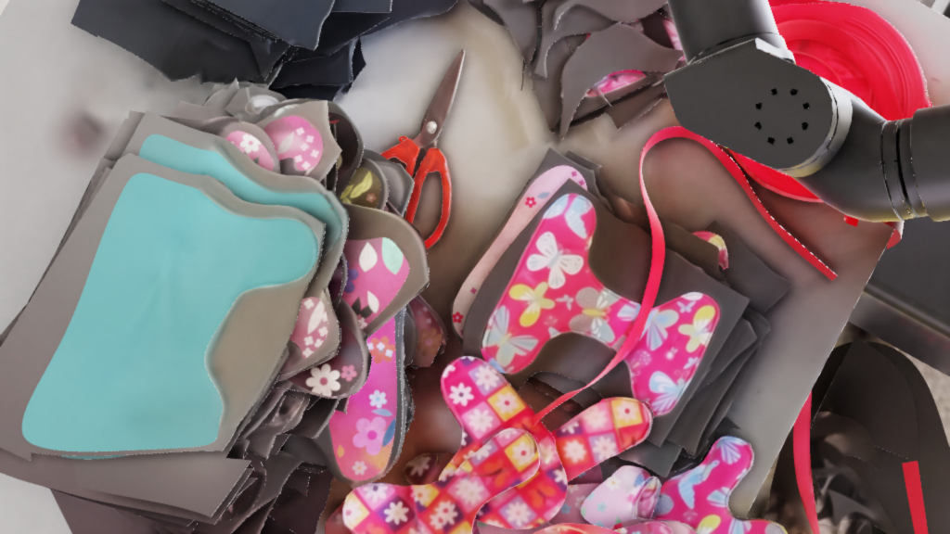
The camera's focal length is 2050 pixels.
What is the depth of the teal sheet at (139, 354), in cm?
177.8
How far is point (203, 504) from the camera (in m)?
1.734
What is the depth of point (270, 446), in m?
1.754
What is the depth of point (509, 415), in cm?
186.3
